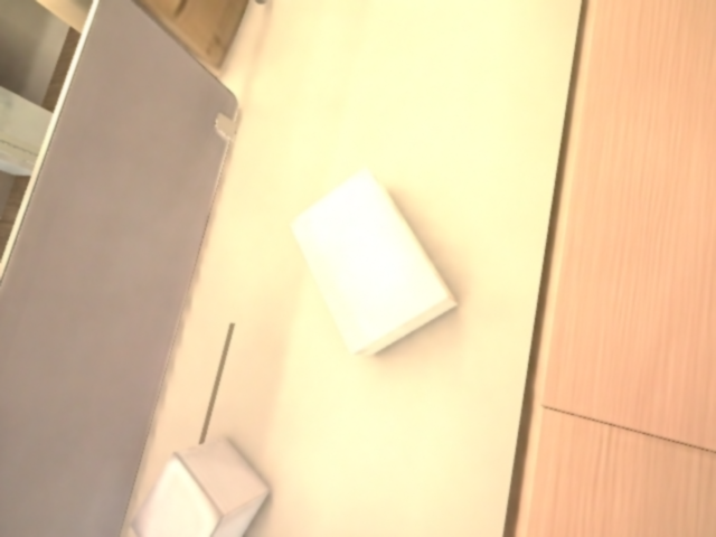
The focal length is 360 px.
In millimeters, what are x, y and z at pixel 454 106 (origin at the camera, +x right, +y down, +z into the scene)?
(169, -283, 628)

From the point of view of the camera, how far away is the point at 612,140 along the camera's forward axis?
383 millimetres

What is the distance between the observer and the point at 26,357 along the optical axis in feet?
1.759

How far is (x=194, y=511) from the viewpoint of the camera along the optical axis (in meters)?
0.530

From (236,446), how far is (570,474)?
54.5 cm

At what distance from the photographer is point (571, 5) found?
585 mm

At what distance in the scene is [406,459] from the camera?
53.8cm

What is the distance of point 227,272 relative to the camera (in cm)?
75.5

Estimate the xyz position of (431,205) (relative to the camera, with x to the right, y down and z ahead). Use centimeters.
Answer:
(12.4, -10.7, 60.7)

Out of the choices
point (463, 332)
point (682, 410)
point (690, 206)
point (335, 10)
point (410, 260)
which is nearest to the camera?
point (682, 410)

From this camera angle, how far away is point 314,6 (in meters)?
0.819

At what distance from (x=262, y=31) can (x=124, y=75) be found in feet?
1.309

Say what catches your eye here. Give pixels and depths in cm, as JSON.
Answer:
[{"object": "white box", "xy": [371, 262], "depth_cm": 53.2}]

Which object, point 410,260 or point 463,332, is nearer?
point 410,260

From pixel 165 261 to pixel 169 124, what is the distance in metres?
0.264

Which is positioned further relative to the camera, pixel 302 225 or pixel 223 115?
pixel 223 115

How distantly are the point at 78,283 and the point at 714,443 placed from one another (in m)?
0.816

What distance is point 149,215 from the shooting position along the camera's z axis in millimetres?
677
